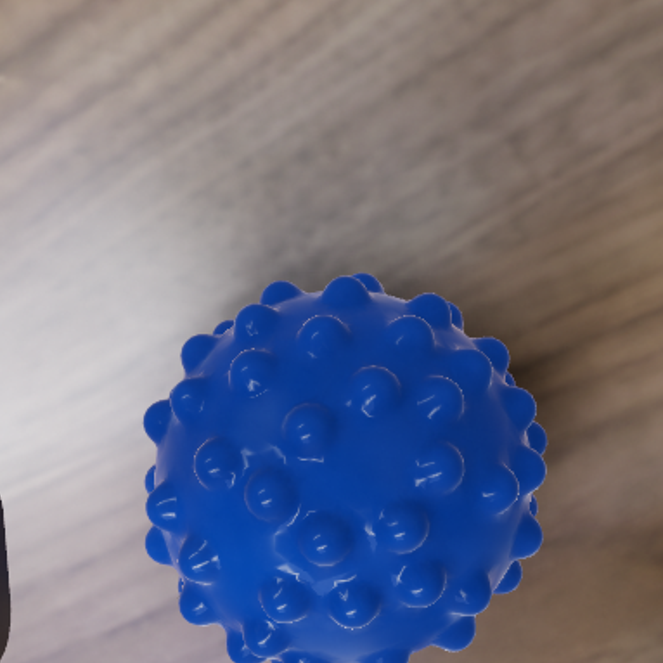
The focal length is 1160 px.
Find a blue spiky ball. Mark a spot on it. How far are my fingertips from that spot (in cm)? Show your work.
Where the fingertips would meet: pixel (341, 538), depth: about 15.5 cm
Blue spiky ball: pixel (319, 537), depth: about 14.8 cm
Ahead = object depth - fingertip depth = 14.8 - 15.5 = -0.7 cm
Right of the fingertips: about -0.3 cm
Down from the fingertips: about -0.1 cm
Straight-line distance = sqrt(ahead^2 + right^2 + down^2) = sqrt((-0.7)^2 + (-0.3)^2 + (-0.1)^2) = 0.8 cm
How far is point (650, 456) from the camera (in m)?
0.211
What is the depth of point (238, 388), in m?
0.157
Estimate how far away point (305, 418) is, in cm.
15.0
